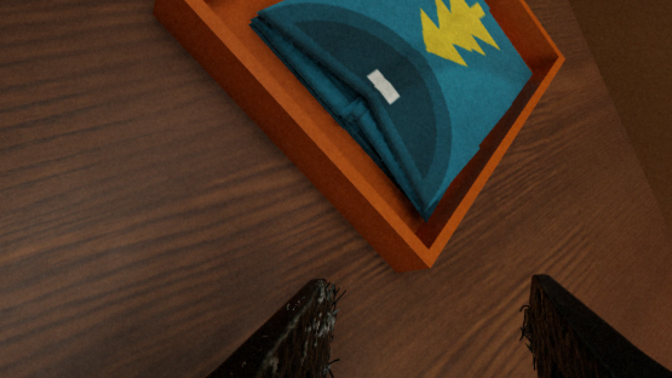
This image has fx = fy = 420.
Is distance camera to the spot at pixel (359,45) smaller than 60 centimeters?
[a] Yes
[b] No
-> a
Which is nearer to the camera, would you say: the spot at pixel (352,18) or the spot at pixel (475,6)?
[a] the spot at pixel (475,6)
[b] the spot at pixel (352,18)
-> b
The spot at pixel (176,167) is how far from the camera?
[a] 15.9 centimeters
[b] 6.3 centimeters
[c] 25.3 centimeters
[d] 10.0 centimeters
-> c
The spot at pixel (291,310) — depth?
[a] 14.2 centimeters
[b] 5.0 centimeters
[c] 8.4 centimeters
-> c
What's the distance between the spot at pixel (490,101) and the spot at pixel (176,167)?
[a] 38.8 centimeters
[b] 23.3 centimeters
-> b
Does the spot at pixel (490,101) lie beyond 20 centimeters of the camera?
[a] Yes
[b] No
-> a
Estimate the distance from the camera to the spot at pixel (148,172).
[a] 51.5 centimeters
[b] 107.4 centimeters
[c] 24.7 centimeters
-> c
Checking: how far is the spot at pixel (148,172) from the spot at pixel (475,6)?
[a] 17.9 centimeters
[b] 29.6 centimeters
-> b
